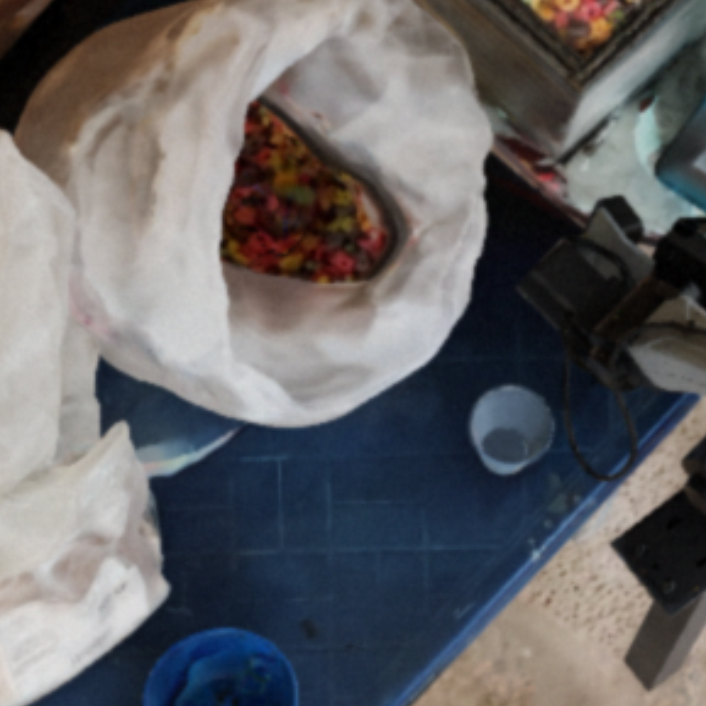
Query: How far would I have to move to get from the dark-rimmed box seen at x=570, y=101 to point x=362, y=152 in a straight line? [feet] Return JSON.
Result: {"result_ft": 0.6}
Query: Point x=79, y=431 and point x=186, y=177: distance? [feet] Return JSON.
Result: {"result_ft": 0.7}
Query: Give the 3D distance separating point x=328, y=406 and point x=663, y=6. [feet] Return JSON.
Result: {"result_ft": 1.4}
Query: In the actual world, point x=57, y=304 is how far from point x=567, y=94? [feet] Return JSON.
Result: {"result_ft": 1.5}
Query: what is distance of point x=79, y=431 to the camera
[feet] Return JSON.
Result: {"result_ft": 10.4}
